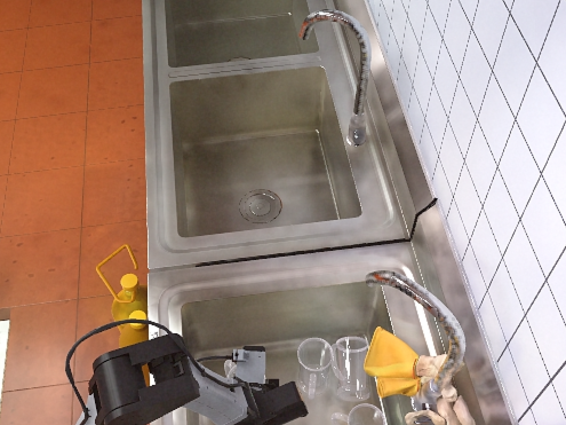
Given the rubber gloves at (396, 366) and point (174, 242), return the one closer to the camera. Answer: The rubber gloves at (396, 366)
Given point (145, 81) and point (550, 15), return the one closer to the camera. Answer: Point (550, 15)
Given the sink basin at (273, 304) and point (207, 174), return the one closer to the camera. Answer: The sink basin at (273, 304)
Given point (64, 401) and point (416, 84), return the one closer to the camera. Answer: Point (416, 84)
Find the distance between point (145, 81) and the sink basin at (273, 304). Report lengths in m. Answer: 0.71m
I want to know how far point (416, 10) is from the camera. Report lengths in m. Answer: 1.31m
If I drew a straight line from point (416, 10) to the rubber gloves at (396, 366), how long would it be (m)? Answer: 0.69m
